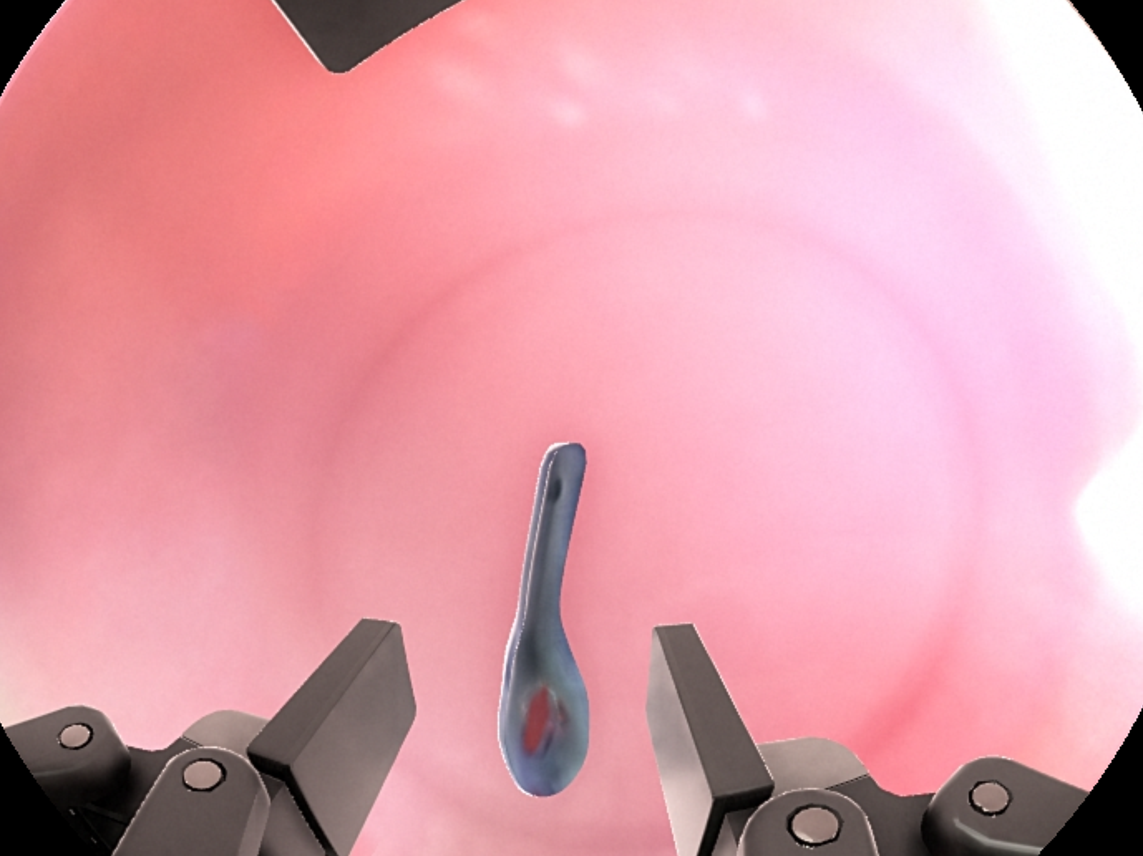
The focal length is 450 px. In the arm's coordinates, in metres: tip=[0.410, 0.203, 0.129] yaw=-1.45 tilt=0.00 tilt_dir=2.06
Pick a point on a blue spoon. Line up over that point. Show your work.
Blue spoon: at (543, 758)
Going straight down, the gripper lands at: (540, 583)
Error right in the image ~ -0.001 m
Error up in the image ~ -0.067 m
Image right, in the arm's axes = (cos(yaw), sin(yaw)) = (cos(-1.45), sin(-1.45)) = (0.121, -0.993)
Image up, in the arm's axes = (-sin(yaw), cos(yaw)) = (0.993, 0.121)
Move = error right * image right + error up * image up = -0.001 * (0.121, -0.993) + (-0.067) * (0.993, 0.121) = (-0.067, -0.007) m
New position = tip + move = (0.410, 0.203) + (-0.067, -0.007) = (0.343, 0.196) m
Distance to move = sqrt((-0.067)**2 + (-0.007)**2) = 0.067 m
Lined up before the move (within 0.02 m)? 0.067 >= 0.02, so no
